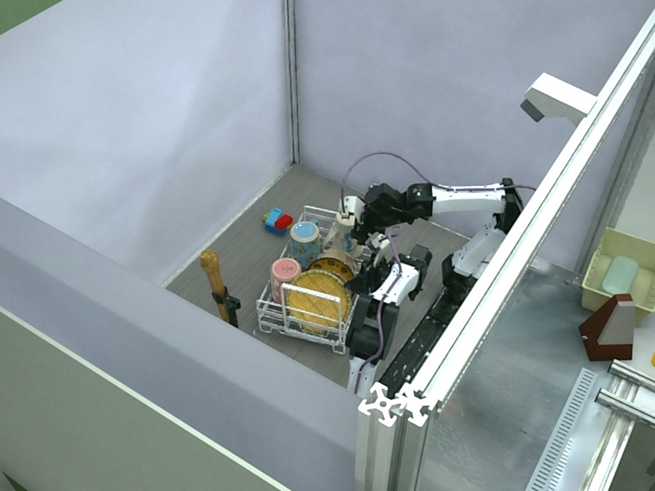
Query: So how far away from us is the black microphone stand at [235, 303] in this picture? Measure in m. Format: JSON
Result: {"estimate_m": 1.85}
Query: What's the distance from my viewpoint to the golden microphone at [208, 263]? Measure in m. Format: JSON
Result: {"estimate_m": 1.80}
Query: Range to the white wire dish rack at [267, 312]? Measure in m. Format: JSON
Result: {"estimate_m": 1.98}
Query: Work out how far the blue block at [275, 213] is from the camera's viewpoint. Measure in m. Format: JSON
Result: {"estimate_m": 2.32}
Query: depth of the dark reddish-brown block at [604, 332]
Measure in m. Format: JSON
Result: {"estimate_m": 1.93}
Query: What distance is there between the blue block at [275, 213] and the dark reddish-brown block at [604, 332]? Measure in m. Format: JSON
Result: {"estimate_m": 1.04}
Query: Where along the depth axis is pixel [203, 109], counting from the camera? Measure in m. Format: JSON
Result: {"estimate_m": 2.04}
